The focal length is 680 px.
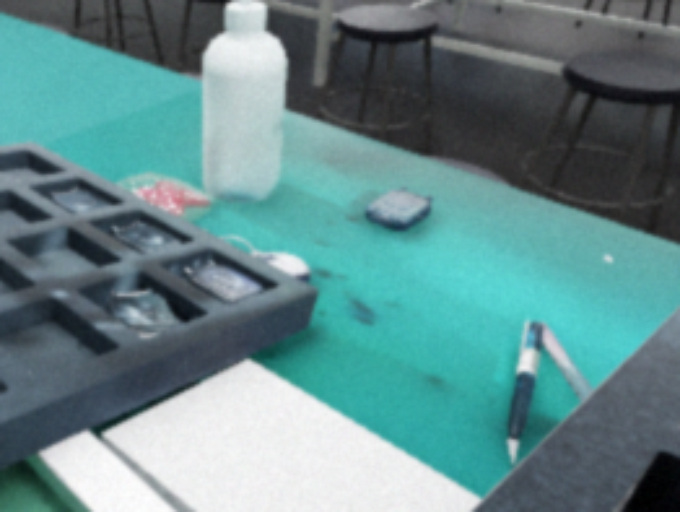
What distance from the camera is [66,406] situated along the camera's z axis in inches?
12.10

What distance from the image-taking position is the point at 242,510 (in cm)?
31.0

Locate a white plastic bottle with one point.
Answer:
[253,120]

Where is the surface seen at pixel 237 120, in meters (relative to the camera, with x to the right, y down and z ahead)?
(-0.093, -0.112, 0.585)

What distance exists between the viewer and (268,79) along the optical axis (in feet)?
1.892

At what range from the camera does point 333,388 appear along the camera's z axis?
437 mm

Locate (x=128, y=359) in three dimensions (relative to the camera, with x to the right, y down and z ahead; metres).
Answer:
(-0.114, 0.055, 0.345)

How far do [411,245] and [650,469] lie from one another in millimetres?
373

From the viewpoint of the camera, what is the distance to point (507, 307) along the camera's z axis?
0.532m

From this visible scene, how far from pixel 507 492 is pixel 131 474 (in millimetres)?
192

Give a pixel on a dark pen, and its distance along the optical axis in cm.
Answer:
(517, 404), 43.1 cm

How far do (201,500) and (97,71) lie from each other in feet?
2.445

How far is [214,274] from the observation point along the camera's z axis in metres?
0.470

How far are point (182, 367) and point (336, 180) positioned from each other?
0.342 meters

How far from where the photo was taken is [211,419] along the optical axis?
0.366 metres

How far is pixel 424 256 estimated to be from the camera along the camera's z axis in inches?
22.88
